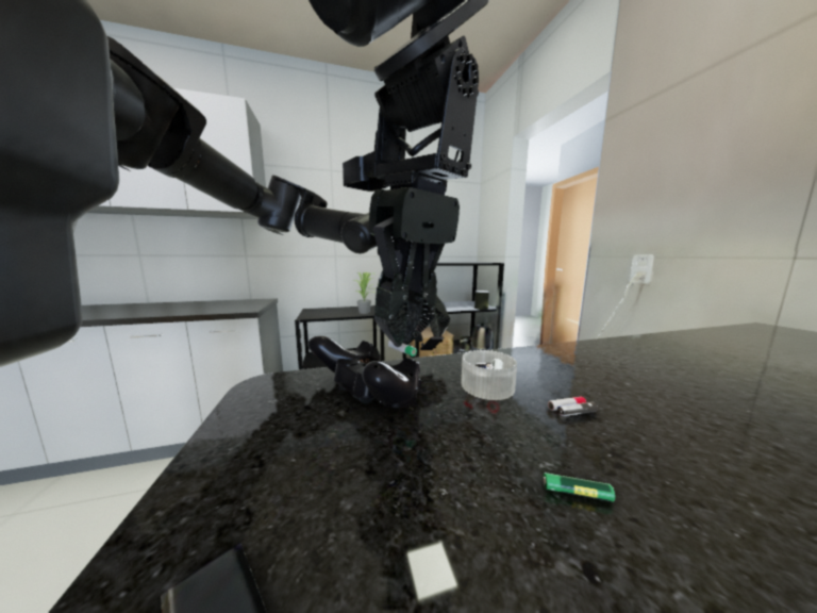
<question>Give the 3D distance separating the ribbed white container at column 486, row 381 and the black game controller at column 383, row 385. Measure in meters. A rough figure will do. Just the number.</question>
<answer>0.13</answer>
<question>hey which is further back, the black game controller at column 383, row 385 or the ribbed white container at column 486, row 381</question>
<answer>ribbed white container</answer>
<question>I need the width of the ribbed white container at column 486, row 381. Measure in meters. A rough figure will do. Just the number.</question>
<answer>0.07</answer>
